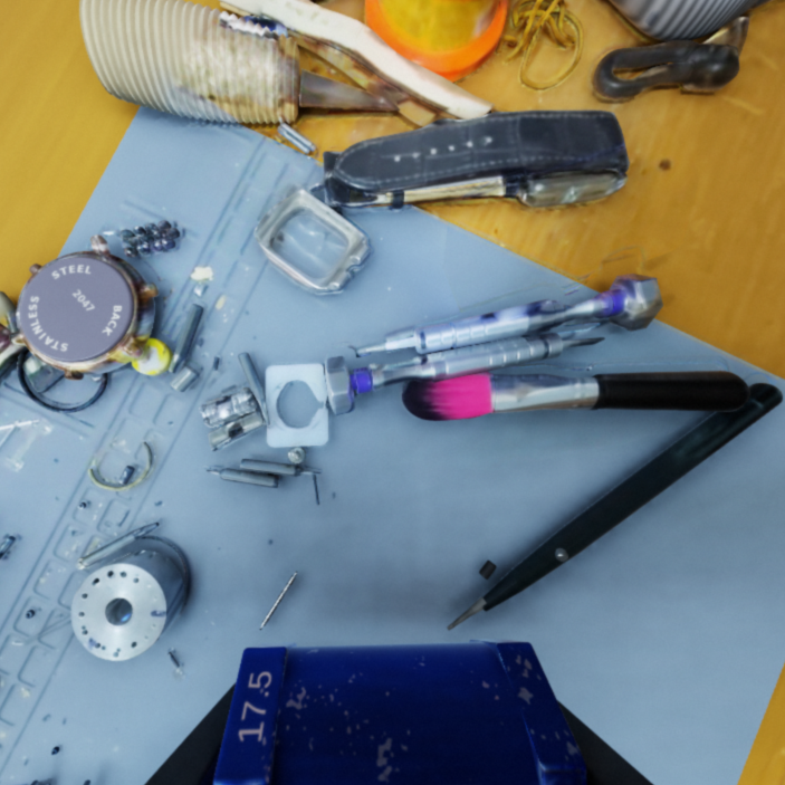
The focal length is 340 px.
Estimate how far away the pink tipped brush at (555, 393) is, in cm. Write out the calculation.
Real size: about 12.2 cm
Endpoints: (402, 398), (748, 387)
Size in the image = sqrt((748 - 402)^2 + (398 - 387)^2) = 346 px
Distance from the camera = focal length * real size / size in the image = 340 * 12.2 / 346 = 12.0 cm
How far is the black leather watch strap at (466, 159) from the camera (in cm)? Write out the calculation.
Real size: about 11.5 cm
Endpoints: (323, 160), (628, 158)
Size in the image = sqrt((628 - 323)^2 + (160 - 158)^2) = 305 px
Distance from the camera = focal length * real size / size in the image = 340 * 11.5 / 305 = 12.8 cm
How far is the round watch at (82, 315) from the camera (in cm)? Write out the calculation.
Real size: about 4.5 cm
Endpoints: (50, 366), (119, 258)
Size in the image = sqrt((119 - 50)^2 + (366 - 258)^2) = 128 px
Distance from the camera = focal length * real size / size in the image = 340 * 4.5 / 128 = 12.0 cm
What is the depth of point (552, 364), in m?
0.137
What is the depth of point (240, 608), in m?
0.129
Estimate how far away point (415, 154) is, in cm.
12.7
